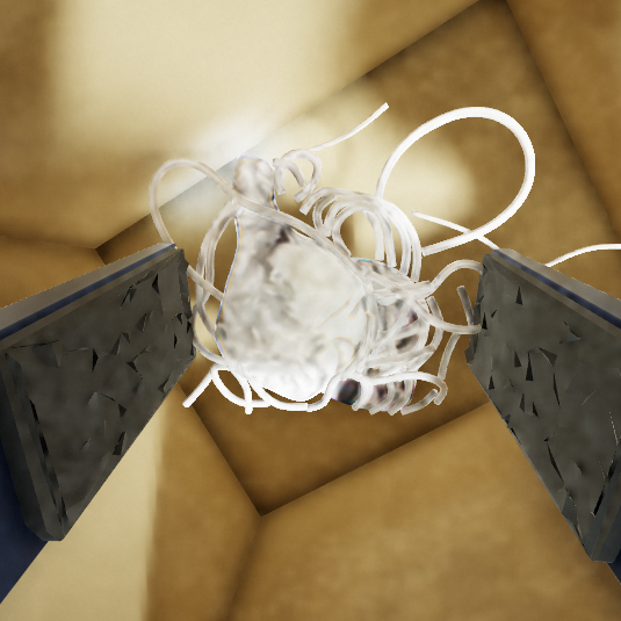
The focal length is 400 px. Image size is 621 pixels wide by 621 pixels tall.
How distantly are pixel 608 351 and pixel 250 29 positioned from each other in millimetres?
82

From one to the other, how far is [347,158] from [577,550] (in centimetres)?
11.3

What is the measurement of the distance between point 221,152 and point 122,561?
0.349 ft

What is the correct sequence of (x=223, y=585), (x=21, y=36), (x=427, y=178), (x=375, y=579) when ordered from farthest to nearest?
(x=427, y=178)
(x=223, y=585)
(x=375, y=579)
(x=21, y=36)

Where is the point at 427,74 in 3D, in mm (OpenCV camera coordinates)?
(35, -71, 123)

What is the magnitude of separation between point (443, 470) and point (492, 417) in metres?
0.026

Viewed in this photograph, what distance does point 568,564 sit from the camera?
0.064 meters

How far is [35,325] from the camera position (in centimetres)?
4.6

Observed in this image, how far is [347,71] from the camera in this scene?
0.385ft

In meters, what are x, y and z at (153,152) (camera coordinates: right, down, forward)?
(-0.039, -0.039, 0.102)

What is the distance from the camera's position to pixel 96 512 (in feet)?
0.269

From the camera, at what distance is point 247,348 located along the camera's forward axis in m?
0.087

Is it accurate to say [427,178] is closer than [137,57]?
No

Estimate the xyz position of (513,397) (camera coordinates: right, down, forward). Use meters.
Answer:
(0.034, 0.015, 0.066)

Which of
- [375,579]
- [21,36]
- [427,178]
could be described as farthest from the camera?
[427,178]

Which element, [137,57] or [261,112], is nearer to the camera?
[137,57]

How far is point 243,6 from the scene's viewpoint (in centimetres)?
7.3

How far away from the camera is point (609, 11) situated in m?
0.091

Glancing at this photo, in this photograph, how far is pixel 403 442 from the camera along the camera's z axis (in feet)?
0.449

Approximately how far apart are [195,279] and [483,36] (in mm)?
111

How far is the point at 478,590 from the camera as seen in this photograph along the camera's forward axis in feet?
0.224

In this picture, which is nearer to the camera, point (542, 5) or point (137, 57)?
point (137, 57)

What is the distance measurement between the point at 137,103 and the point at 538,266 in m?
0.082
